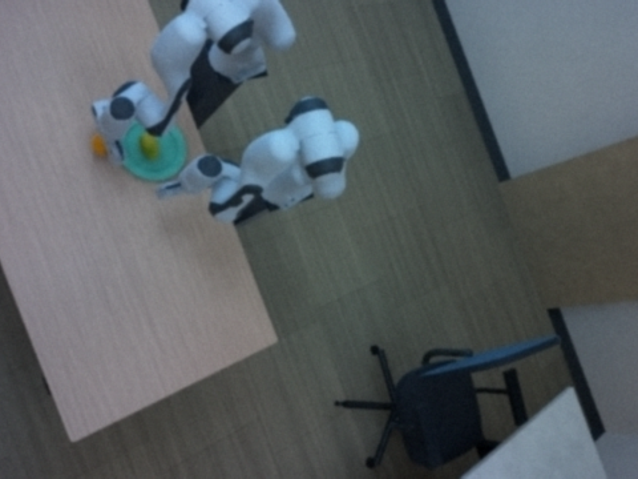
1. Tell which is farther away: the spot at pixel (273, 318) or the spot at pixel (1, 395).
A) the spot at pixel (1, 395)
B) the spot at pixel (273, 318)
B
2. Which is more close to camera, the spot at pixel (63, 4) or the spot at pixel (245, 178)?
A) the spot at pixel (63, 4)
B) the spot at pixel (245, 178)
B
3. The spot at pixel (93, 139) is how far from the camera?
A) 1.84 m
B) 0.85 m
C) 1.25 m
A
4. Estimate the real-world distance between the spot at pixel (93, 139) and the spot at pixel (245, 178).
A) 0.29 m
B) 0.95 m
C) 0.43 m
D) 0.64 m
D
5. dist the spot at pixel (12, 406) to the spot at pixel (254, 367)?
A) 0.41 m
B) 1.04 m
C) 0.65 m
B
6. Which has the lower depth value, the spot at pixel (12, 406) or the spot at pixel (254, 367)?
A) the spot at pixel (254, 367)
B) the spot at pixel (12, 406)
B
